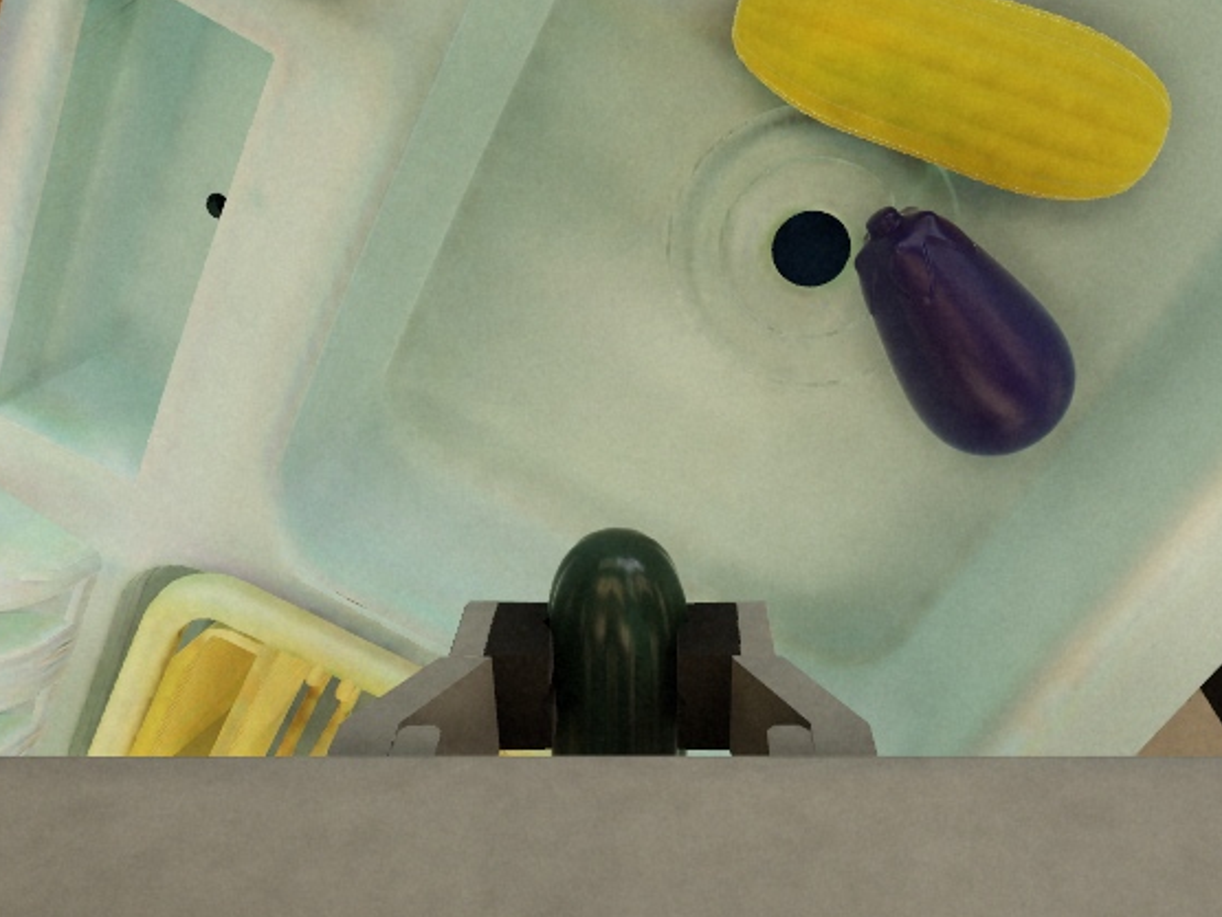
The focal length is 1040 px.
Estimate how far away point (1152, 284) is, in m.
0.237
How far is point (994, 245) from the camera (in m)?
0.237
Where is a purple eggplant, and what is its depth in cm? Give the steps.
Pixel: (968, 385)
Endpoints: (861, 243), (1050, 431)
Apparent span = √((1050 - 861)² + (431 - 243)²) = 267 px
Actual span ≈ 5.6 cm
Distance = focal length × actual span / apparent span = 1040 × 5.6 / 267 = 21.8 cm
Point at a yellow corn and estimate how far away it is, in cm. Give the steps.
Pixel: (981, 60)
Endpoints: (738, 4), (1162, 146)
Apparent span = √((1162 - 738)² + (146 - 4)²) = 447 px
Actual span ≈ 8.5 cm
Distance = focal length × actual span / apparent span = 1040 × 8.5 / 447 = 19.8 cm
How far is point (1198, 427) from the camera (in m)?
0.206
